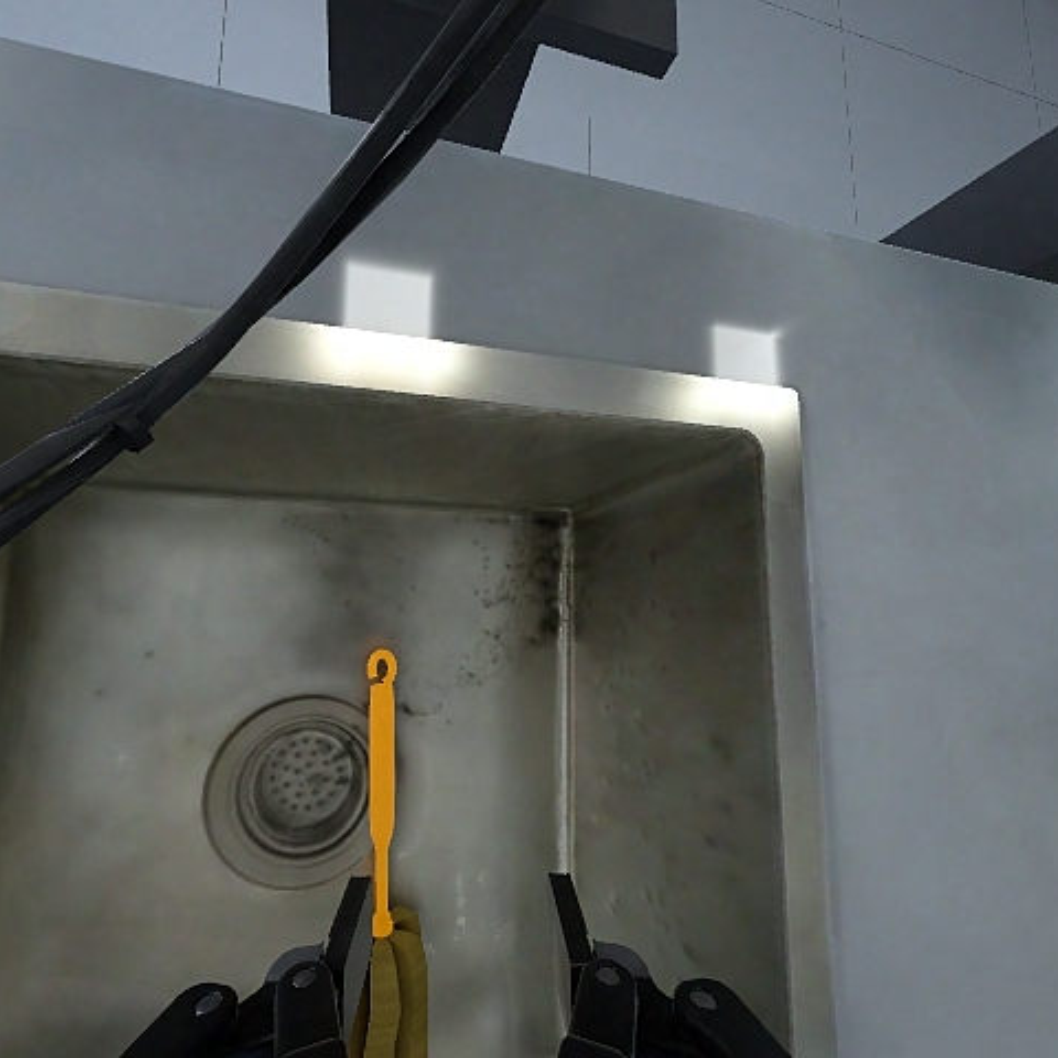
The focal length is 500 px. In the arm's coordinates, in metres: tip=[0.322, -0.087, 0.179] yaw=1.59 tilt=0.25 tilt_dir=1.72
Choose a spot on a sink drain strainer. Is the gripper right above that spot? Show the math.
Sink drain strainer: pixel (292, 768)
Where the gripper would land: (401, 738)
Offset right in the picture ~ -0.068 m
Offset up in the picture ~ -0.021 m
Picture right, in the arm's axes = (cos(yaw), sin(yaw)) = (cos(1.59), sin(1.59)) = (-0.019, 1.000)
Picture up, in the arm's axes = (-sin(yaw), cos(yaw)) = (-1.000, -0.019)
Move = offset right * picture right + offset up * picture up = -0.068 * (-0.019, 1.000) + (-0.021) * (-1.000, -0.019) = (0.022, -0.068) m
Target = tip + move = (0.322, -0.087) + (0.022, -0.068) = (0.344, -0.155) m
Distance to move = sqrt(0.022**2 + (-0.068)**2) = 0.071 m
Lined up (within 0.02 m)? 0.071 >= 0.02, so no
